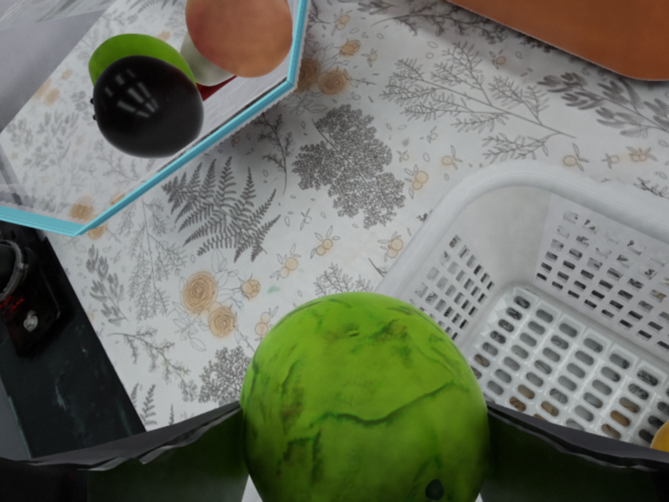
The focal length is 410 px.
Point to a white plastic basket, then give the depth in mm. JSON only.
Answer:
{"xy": [530, 200], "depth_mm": 207}

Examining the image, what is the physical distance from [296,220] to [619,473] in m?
0.33

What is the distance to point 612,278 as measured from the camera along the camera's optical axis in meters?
0.21

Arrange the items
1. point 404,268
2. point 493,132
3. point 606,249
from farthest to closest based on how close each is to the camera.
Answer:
point 493,132 → point 606,249 → point 404,268

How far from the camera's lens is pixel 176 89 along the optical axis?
259 mm

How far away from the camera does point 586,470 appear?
0.06 metres

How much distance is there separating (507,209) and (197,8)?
0.789 feet

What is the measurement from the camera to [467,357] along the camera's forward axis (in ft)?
0.91

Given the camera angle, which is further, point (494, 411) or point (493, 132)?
point (493, 132)

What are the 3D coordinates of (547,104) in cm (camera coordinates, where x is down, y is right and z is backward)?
(-11.3, 16.5, -31.2)

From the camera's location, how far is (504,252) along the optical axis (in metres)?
0.25

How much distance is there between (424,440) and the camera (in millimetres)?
86

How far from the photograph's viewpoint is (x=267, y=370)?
102 millimetres

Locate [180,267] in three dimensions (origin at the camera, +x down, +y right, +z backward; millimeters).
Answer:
(16, -151, -411)

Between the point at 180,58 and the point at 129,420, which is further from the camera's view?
the point at 129,420

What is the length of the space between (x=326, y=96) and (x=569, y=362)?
30.7 centimetres

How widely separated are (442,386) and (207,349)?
316mm

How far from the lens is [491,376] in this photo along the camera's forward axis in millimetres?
268

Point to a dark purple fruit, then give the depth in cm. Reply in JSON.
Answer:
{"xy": [127, 92], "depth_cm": 24.8}
